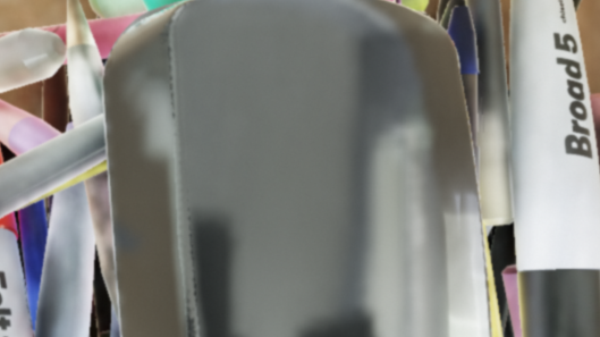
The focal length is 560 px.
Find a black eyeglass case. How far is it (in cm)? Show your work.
Location: (380, 333)
Edges: (113, 249), (482, 223)
Apparent size = √((482 - 113)² + (249 - 223)²) = 370 px
True size ≈ 6.3 cm
Depth = focal length × true size / apparent size = 560 × 6.3 / 370 = 9.5 cm
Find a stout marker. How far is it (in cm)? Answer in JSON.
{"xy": [567, 225], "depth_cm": 12.0}
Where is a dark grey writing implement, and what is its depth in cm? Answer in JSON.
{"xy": [74, 153], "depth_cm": 10.5}
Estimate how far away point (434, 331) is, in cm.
9.3
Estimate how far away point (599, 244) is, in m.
0.120
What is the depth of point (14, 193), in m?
0.099
